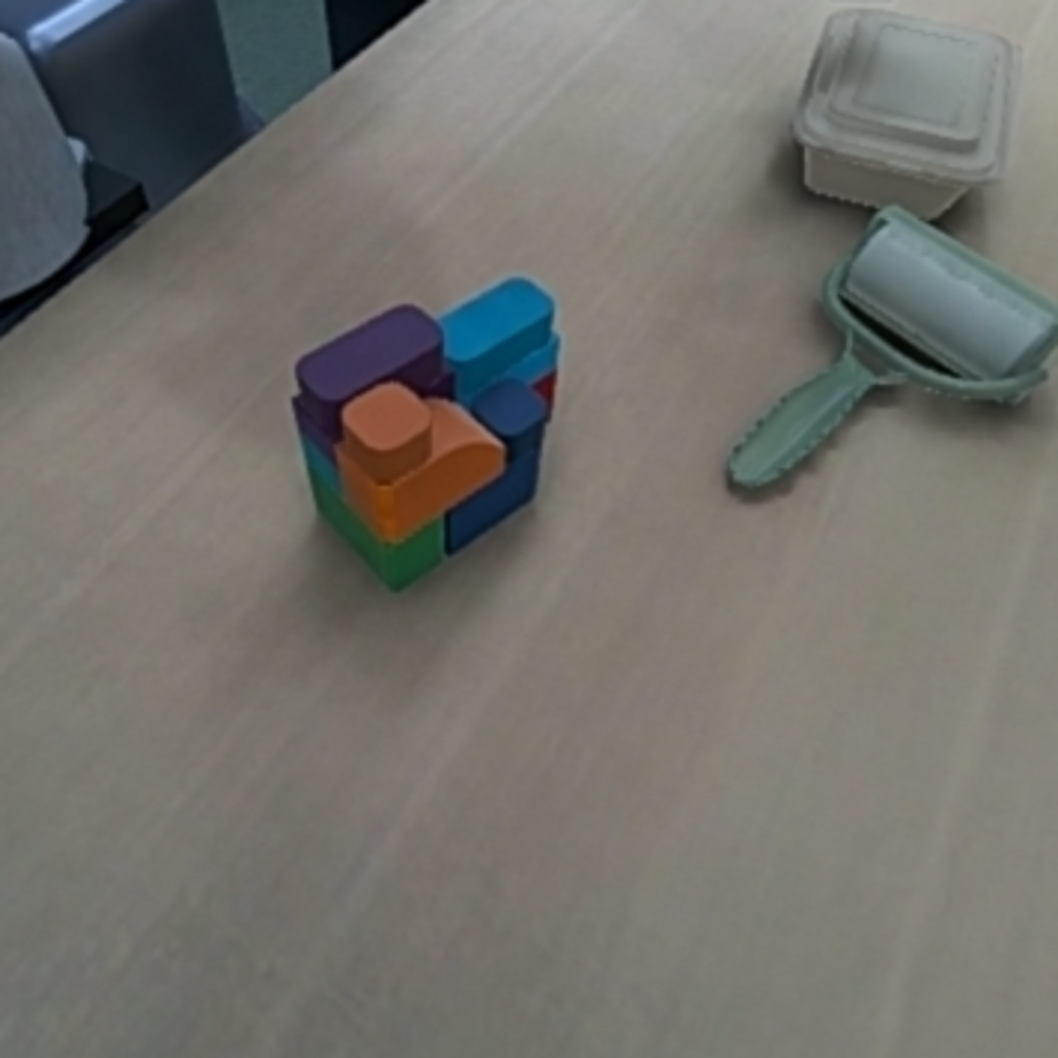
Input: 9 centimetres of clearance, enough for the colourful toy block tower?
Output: No
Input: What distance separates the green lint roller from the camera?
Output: Roughly 44.8 centimetres from the viewpoint.
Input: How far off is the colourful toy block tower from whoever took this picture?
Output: Somewhere near 33.0 centimetres.
